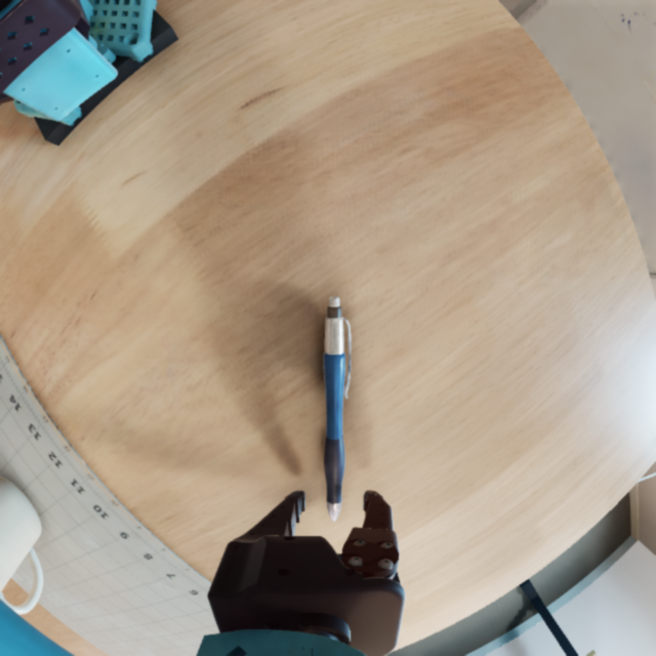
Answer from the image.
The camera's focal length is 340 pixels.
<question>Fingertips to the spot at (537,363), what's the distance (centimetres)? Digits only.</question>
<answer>15</answer>
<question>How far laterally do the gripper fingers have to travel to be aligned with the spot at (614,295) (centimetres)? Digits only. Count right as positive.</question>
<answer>21</answer>
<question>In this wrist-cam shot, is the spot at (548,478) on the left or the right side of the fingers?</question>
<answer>right</answer>
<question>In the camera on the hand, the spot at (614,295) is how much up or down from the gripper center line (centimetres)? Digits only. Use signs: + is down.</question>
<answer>-12</answer>
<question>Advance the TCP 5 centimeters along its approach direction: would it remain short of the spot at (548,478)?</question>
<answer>no</answer>
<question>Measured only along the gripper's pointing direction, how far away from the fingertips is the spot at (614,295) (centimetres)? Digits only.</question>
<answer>1</answer>
